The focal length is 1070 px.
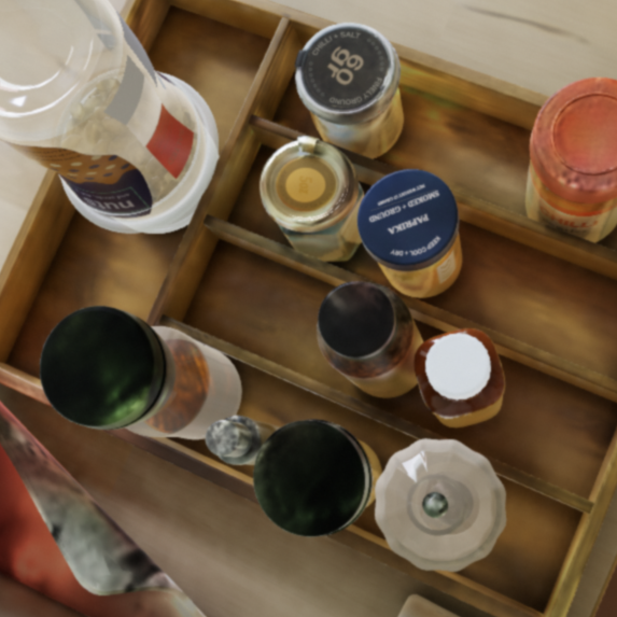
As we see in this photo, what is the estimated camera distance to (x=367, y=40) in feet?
1.825

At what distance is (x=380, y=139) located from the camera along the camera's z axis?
605 mm

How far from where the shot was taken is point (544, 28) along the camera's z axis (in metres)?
0.641

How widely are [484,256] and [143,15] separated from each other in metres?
0.252

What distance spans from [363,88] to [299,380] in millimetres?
159

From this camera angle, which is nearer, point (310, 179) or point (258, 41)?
point (310, 179)

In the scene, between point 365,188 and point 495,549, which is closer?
point 495,549

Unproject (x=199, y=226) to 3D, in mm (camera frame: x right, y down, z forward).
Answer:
(-62, -46, 602)

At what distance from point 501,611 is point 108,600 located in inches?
9.02

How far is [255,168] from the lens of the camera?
645 mm

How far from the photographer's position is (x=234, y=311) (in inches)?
24.91

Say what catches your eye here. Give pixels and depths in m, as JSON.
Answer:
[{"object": "dark-lidded container", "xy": [293, 475], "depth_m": 0.477}, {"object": "tall clear plastic jar", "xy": [65, 98], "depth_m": 0.450}, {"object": "mill", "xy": [461, 503], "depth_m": 0.468}]

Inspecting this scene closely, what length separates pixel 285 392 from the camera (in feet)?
2.032

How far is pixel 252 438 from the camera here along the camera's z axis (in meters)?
0.491

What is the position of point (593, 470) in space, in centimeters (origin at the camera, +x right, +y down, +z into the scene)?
(15.5, 8.8, 58.4)

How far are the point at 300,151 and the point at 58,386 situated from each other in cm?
18.6

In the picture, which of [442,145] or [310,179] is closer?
[310,179]

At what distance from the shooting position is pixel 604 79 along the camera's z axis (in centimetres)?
50.0
